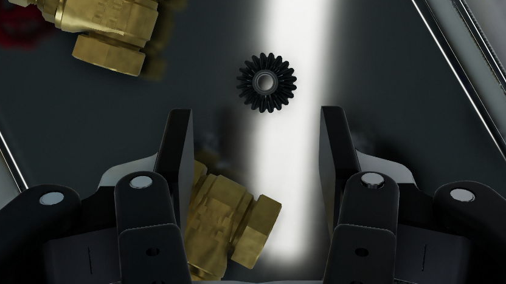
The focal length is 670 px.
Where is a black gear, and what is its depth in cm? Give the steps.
Pixel: (270, 97)
Edges: (266, 55), (266, 109)
Apparent span = 109 - 55 = 54 px
True span: about 1.9 cm
Depth = focal length * true span / apparent span = 670 * 1.9 / 54 = 23.6 cm
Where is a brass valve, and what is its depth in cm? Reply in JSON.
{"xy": [71, 1], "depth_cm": 22.0}
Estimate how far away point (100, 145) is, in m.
0.243
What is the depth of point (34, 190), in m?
0.147
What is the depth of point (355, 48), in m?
0.237
